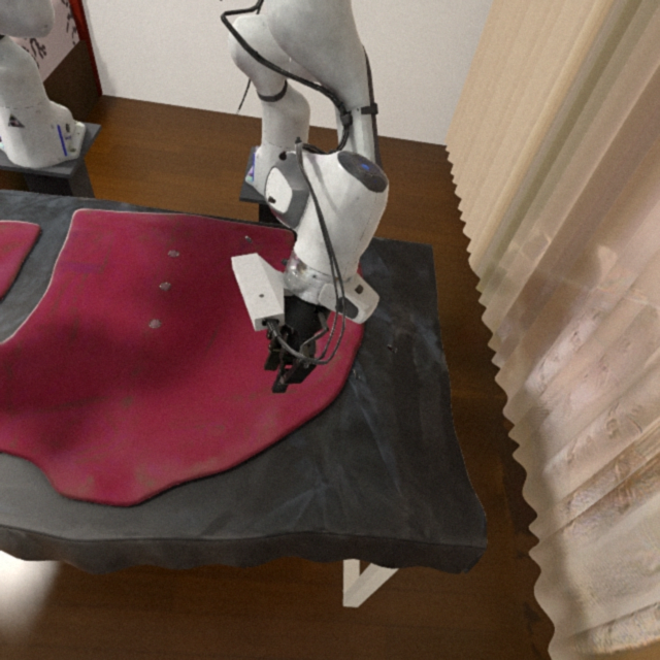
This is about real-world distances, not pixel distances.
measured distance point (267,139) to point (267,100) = 100 mm
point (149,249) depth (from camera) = 1070 mm
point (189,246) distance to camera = 1092 mm
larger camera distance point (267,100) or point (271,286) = point (267,100)
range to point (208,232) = 1130 mm
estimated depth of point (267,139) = 1142 mm
